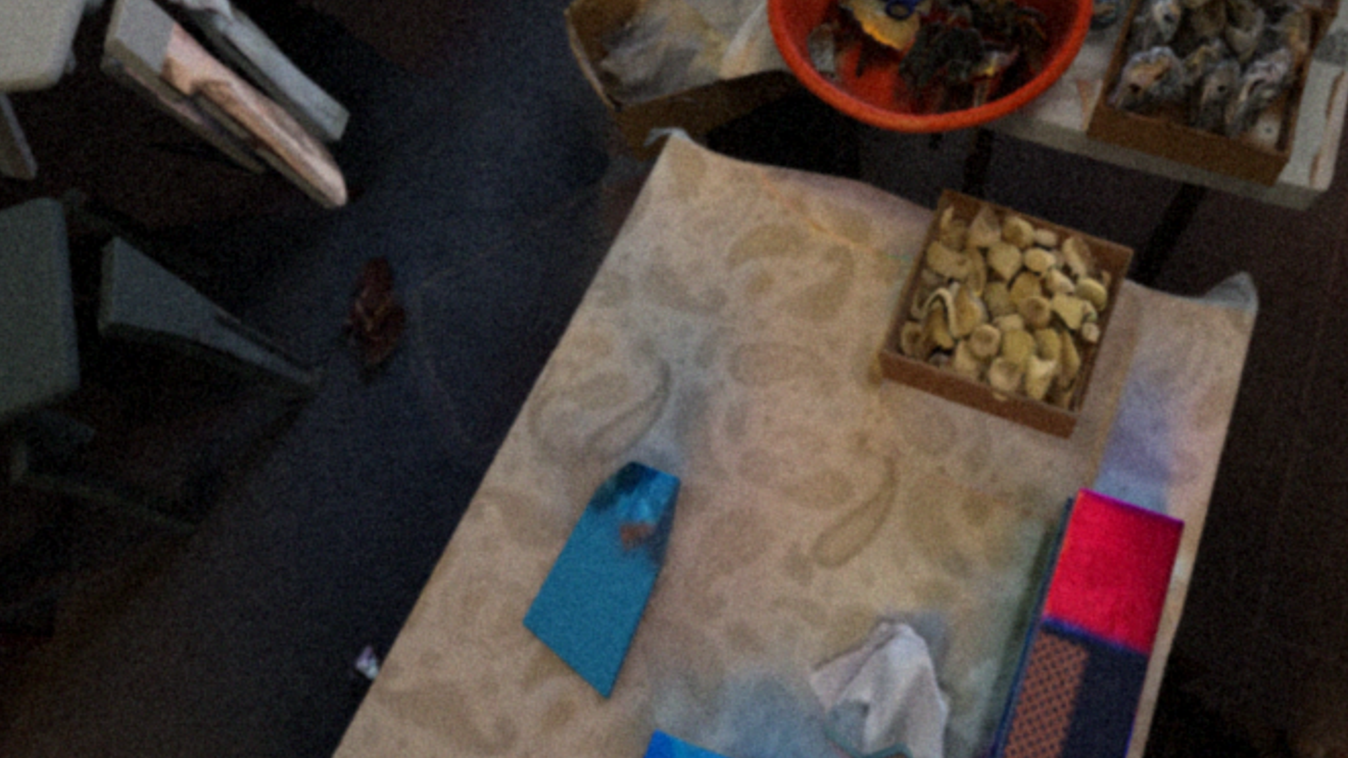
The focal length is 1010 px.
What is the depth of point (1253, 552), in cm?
174.0
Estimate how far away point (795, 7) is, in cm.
135.3
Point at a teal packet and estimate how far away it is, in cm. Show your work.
Location: (570, 599)
Edges: (565, 661), (645, 465)
Size in pixels = √((645 − 565)² + (661 − 465)²) = 212 px
Physical size ≈ 21.9 cm
Depth = focal length × physical size ÷ size in pixels = 1010 × 21.9 ÷ 212 = 104.3 cm
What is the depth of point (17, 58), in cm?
157.2
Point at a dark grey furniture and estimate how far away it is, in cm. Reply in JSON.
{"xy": [188, 323], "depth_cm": 170.5}
